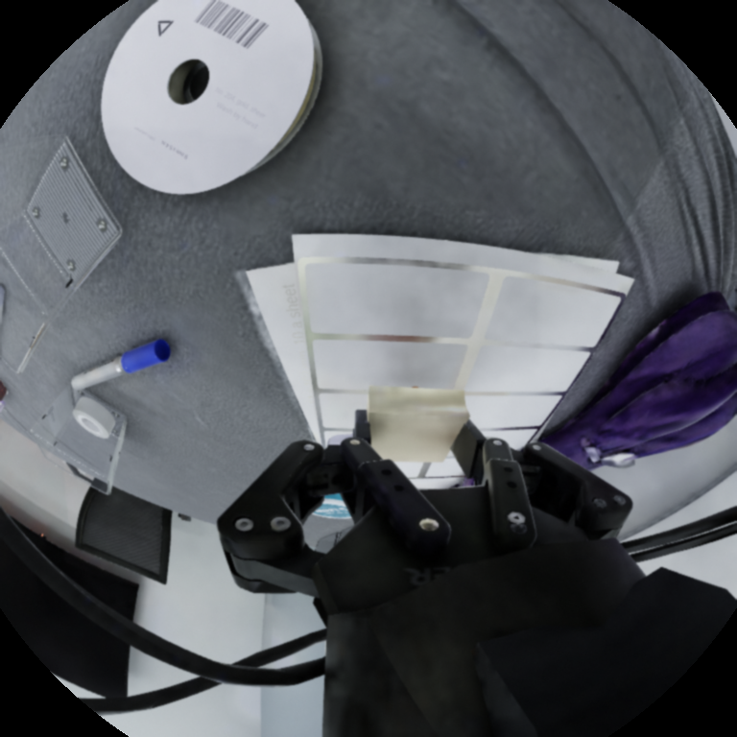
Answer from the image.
depth check: the clear container at column 79, row 451 vs the cream block at column 423, row 437, which is farther
The clear container.

How far is the marker at column 112, row 368 away from the cream block at column 423, row 437? Roughly is fine.
My estimate is 0.24 meters.

I'm trying to tell which is farther from the camera, the ribbon spool at column 165, row 144 or the marker at column 112, row 368.
The marker is deeper.

What depth would a depth sensor at the camera report for point column 622, row 216? Roughly is fine.
0.11 meters.

Point column 276, row 225 and point column 294, row 285: which one is nearer to the camera?
Looks like point column 276, row 225.

